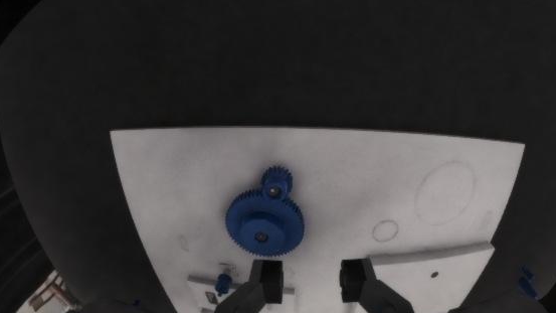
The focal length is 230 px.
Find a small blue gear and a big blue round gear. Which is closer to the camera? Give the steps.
Small blue gear: at (274, 178), depth ≈ 15.2 cm
Big blue round gear: at (288, 235), depth ≈ 17.5 cm
Comparison: 15.2 < 17.5
Closer to the camera: small blue gear
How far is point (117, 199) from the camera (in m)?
0.192
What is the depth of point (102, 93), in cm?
15.2
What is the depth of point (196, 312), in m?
0.244
